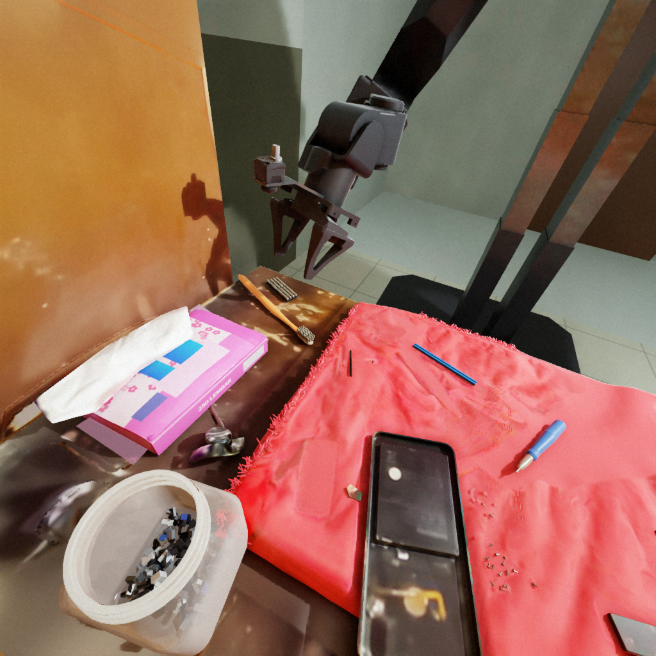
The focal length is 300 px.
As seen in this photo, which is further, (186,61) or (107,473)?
(186,61)

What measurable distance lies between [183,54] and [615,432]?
1.908 ft

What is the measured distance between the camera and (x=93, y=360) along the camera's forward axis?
0.940 ft

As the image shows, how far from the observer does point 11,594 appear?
202mm

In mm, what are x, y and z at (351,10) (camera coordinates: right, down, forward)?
(98, -1332, 1271)

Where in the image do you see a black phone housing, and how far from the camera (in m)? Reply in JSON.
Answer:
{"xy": [433, 555], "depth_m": 0.227}

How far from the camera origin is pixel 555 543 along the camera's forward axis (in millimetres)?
239

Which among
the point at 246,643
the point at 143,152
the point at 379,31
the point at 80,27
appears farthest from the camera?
the point at 379,31

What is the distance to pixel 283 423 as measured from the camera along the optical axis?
289 mm

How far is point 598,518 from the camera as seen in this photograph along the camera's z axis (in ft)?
0.840

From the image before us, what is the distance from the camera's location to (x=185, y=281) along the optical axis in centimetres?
40.0

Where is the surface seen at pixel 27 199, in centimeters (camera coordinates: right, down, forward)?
(-22.7, -9.7, 22.9)

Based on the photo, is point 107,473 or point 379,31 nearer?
point 107,473

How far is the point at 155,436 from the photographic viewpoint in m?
0.264

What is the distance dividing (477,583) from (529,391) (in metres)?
0.231

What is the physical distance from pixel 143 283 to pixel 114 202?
0.298 ft

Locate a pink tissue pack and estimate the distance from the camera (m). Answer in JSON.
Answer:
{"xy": [136, 375], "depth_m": 0.300}

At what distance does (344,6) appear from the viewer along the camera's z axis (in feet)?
3.999

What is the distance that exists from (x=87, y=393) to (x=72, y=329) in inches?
2.76
